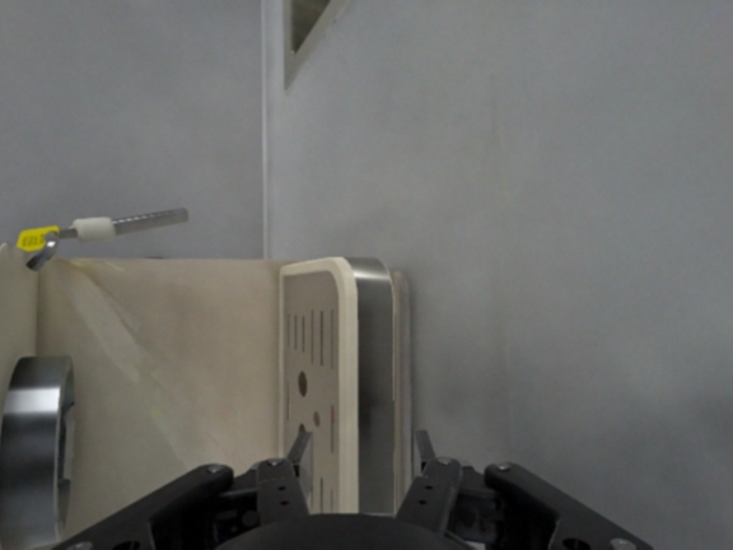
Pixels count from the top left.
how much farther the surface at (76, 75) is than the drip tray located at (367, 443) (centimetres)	21
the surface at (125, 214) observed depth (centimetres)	44
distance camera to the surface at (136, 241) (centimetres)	44
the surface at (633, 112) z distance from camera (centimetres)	14
